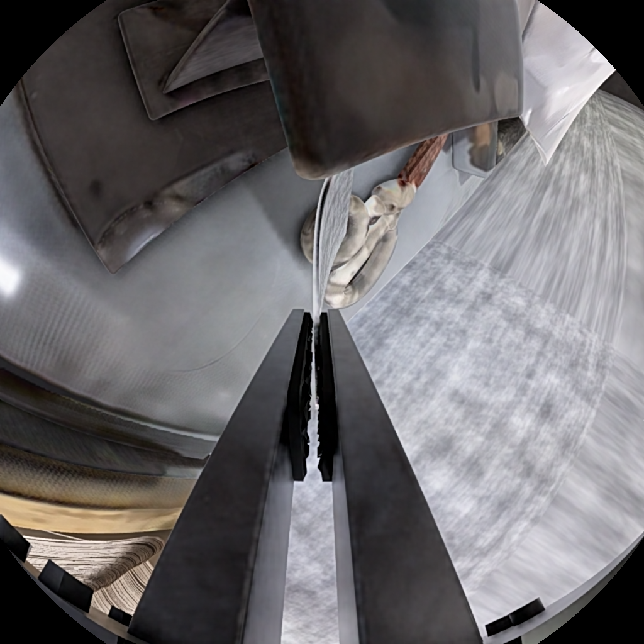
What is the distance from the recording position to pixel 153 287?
0.352 ft

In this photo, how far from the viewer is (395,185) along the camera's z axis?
6.45 inches

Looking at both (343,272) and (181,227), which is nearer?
(181,227)

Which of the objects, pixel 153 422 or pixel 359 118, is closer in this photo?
pixel 359 118

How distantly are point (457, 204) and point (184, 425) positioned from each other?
386 mm

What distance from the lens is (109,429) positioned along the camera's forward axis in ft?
0.393

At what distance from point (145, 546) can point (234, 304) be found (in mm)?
194

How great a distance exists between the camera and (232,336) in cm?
16.0

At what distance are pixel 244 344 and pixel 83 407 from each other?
113 mm

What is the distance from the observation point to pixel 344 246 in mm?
173

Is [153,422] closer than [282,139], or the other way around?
[282,139]

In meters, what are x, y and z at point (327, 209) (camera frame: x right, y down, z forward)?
(0.002, -0.041, 0.090)

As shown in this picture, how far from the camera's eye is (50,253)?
6.3 centimetres

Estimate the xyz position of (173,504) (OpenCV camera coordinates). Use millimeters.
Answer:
(-96, 118, 126)

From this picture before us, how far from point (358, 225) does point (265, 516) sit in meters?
0.172

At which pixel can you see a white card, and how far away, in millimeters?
(328, 223), 100 millimeters

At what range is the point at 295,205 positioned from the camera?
0.140m

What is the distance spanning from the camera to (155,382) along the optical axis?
13.3cm
